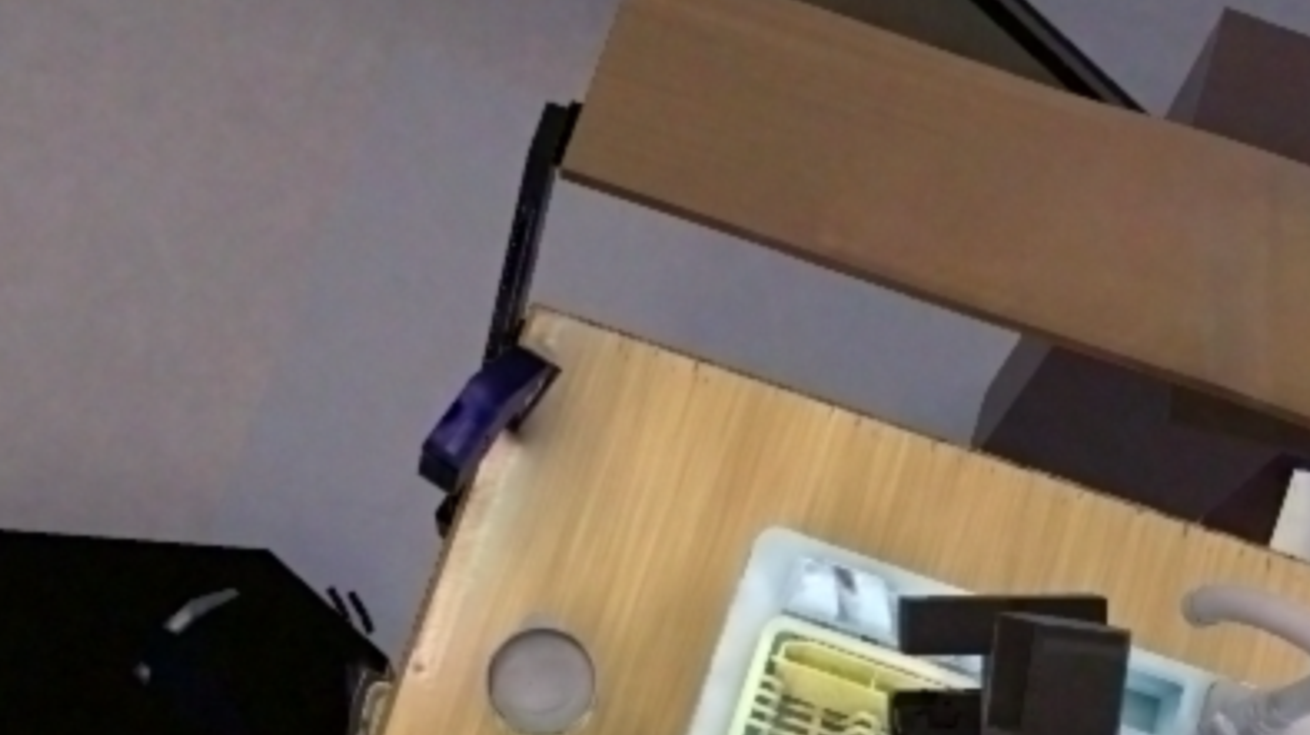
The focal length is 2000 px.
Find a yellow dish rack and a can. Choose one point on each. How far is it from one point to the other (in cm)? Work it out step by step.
Yellow dish rack: pixel (839, 693), depth ≈ 111.3 cm
Can: pixel (540, 713), depth ≈ 112.3 cm
Gap in the image plane ≈ 16.8 cm
Depth gap = 112.3 - 111.3 = 1.0 cm
Total distance = √(gap in the image plane² + depth gap²) = √(16.8² + 1.0²) = 16.8 cm
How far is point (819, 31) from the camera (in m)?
1.20
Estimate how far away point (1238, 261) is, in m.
1.19
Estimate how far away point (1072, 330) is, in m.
1.17
